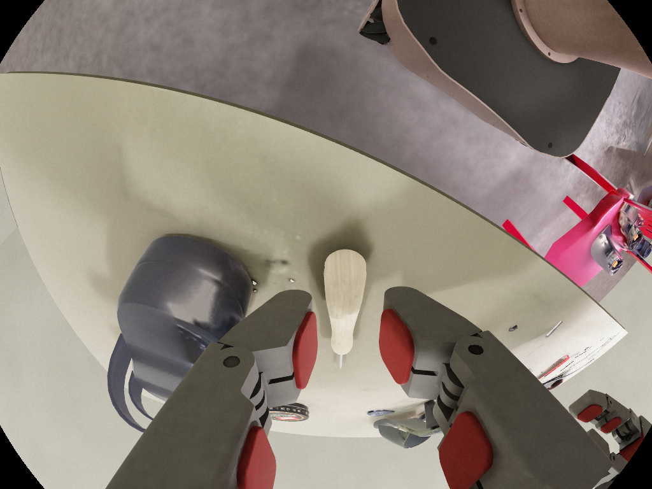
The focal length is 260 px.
<question>Less than 5.3 cm between the lens and the dark platform sandal located at 197,278? (yes/no)</question>
<answer>no</answer>
<question>Is the awl located at 344,296 further back in the scene than point 575,268? (yes/no)</question>
<answer>no</answer>
<question>Tell me if point 451,333 is beyond 20 cm from the camera. (yes/no)</question>
<answer>no</answer>
